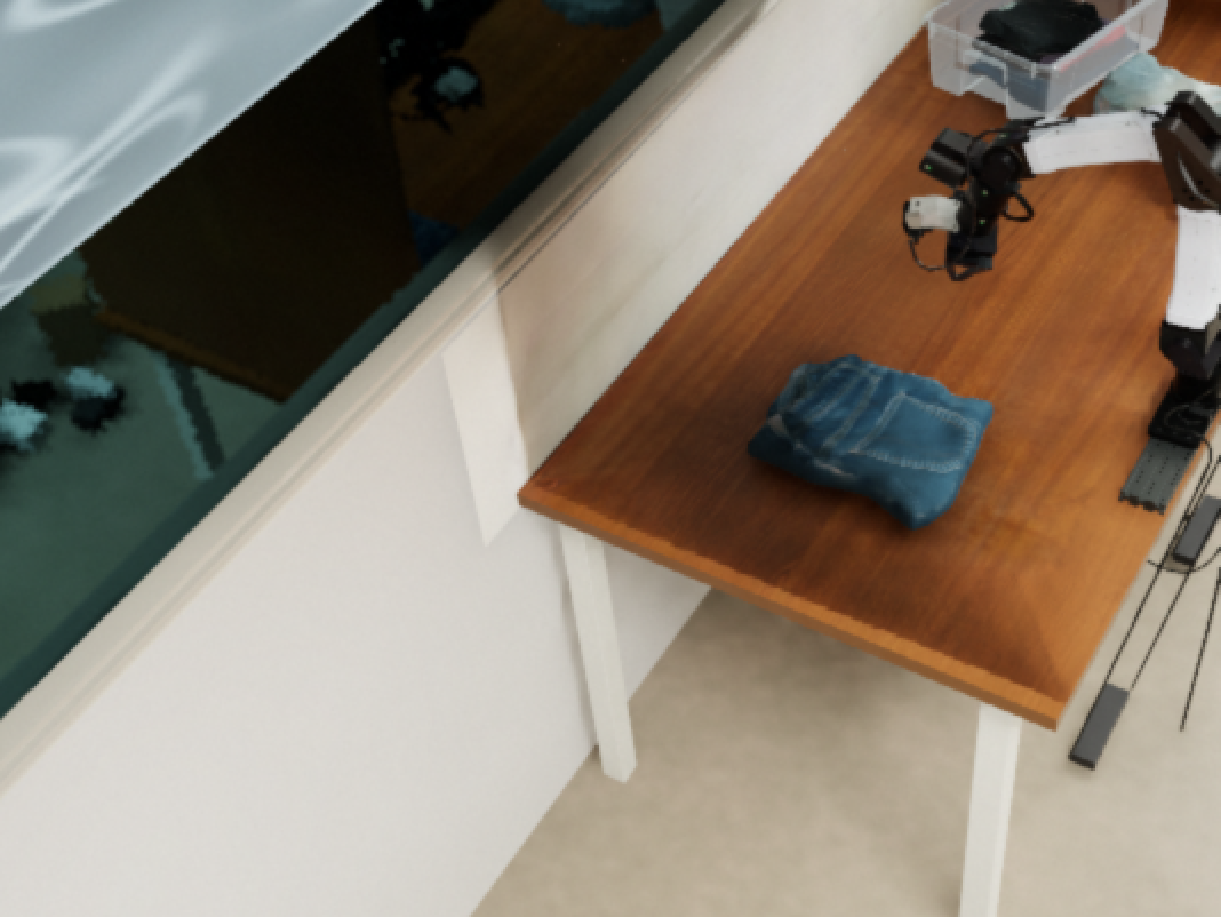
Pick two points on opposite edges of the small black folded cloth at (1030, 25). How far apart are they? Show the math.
Real span ≈ 19.6 cm
Edge pixels: (983, 31), (1097, 18)
Span in the image = sqrt((1097 - 983)^2 + (31 - 18)^2) = 115 px
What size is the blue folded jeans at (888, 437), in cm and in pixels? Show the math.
Real span ≈ 30.1 cm
Edge pixels: (782, 389), (967, 473)
Span in the image = sqrt((967 - 782)^2 + (473 - 389)^2) = 203 px
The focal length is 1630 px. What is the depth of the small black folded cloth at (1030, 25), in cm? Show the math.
Distance = focal length * real span / span in the image = 1630 * 19.6 / 115 = 277.8 cm
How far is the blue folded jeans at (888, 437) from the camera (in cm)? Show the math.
Distance = focal length * real span / span in the image = 1630 * 30.1 / 203 = 241.7 cm
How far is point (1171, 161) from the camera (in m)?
2.00
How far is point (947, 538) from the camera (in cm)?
219.4
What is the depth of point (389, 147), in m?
1.95
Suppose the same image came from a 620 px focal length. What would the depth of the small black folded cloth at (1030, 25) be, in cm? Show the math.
Distance = focal length * real span / span in the image = 620 * 19.6 / 115 = 105.7 cm
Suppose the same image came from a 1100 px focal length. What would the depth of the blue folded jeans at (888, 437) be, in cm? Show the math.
Distance = focal length * real span / span in the image = 1100 * 30.1 / 203 = 163.1 cm
